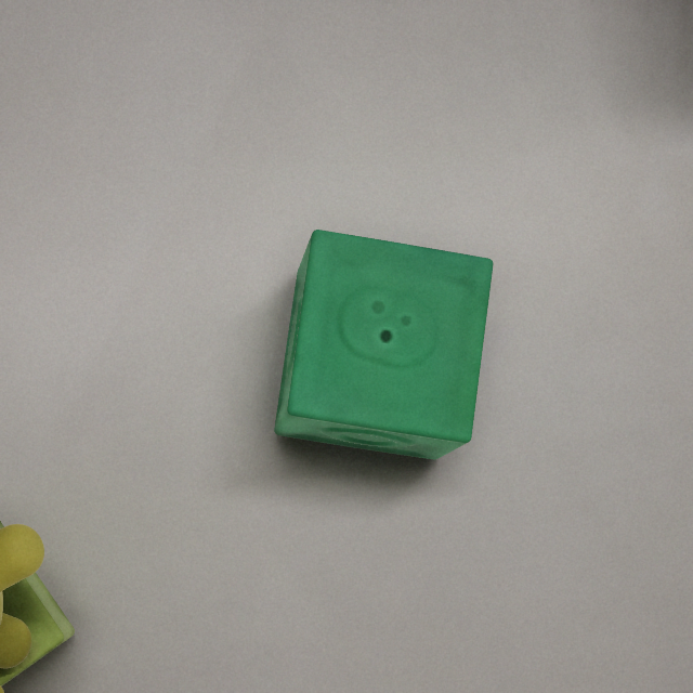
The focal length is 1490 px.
**In this picture, how far from the camera is point (117, 327)?**
474 mm

**Do you think the green cube at (409, 328) or point (605, 46) is closer to the camera?**
the green cube at (409, 328)

**how about point (199, 66), is it farther than 300 mm from the camera
Yes or no?**
yes

